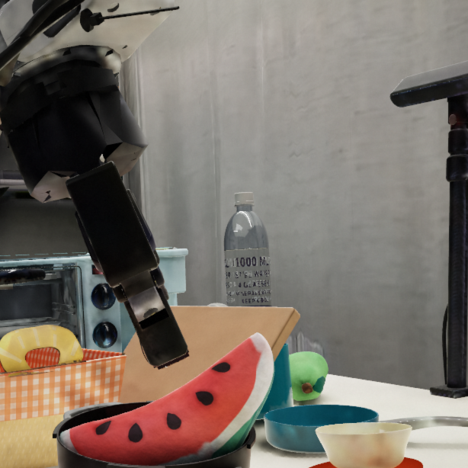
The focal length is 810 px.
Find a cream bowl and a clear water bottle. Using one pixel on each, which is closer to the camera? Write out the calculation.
Cream bowl: pixel (347, 451), depth ≈ 64.5 cm
Clear water bottle: pixel (244, 270), depth ≈ 128.2 cm
Comparison: 64.5 < 128.2
Closer: cream bowl
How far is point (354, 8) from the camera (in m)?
1.763
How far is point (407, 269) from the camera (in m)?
1.706
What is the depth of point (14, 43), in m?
0.371
